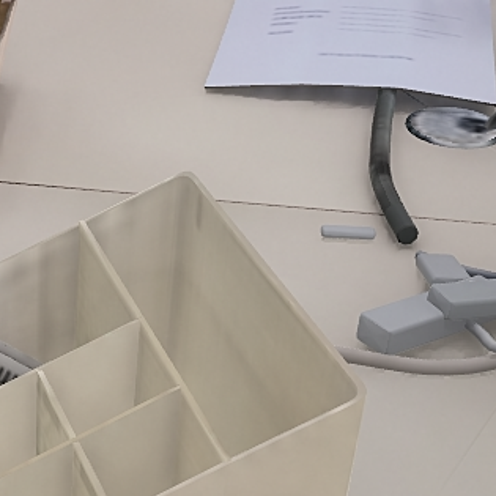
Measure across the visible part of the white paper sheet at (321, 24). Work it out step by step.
True size ≈ 21.6 cm
Edge pixels: (228, 19), (492, 35)
Size in pixels = √((492 - 228)² + (35 - 19)²) = 264 px
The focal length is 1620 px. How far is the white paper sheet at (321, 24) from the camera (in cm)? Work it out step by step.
Depth = focal length · true size / size in pixels = 1620 · 21.6 / 264 = 132.5 cm
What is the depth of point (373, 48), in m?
1.275
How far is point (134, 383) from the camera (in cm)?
77.7
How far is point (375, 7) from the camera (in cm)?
135.0
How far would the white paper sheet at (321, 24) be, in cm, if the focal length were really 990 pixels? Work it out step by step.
Depth = focal length · true size / size in pixels = 990 · 21.6 / 264 = 81.0 cm
